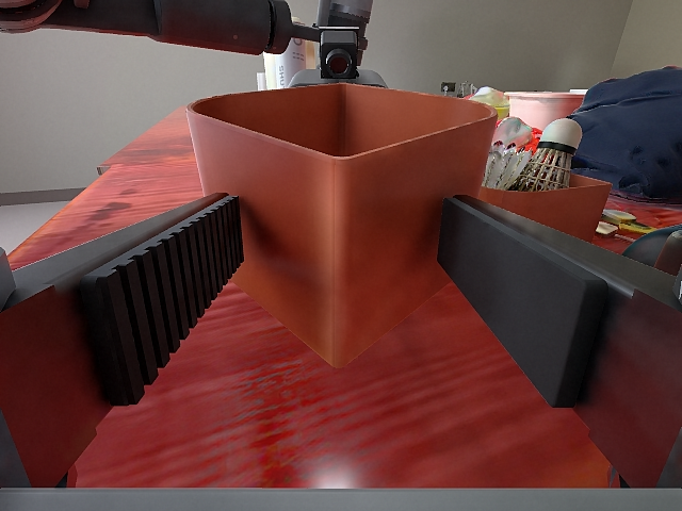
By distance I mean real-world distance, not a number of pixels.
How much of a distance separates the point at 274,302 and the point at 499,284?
0.070 m

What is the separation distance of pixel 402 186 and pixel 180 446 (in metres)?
0.132

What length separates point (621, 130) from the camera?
47.4 centimetres

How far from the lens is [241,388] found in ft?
0.534

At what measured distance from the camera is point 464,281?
85 millimetres

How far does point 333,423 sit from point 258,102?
0.459 ft

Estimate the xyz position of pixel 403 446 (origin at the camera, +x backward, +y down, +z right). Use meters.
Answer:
(-0.137, 0.076, 0.025)

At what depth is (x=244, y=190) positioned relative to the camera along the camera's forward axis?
3.88 inches

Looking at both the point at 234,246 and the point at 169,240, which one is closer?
the point at 169,240

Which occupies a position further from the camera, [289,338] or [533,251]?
[289,338]

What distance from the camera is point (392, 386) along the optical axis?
16.4 centimetres

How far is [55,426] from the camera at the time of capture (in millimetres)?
40

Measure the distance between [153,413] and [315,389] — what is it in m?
0.071

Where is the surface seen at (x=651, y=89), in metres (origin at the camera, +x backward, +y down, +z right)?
(-0.513, -0.245, 0.460)

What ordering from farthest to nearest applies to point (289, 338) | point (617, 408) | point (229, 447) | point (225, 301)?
point (225, 301), point (289, 338), point (229, 447), point (617, 408)

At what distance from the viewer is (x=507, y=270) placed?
6.3 cm

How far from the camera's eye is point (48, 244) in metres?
0.304
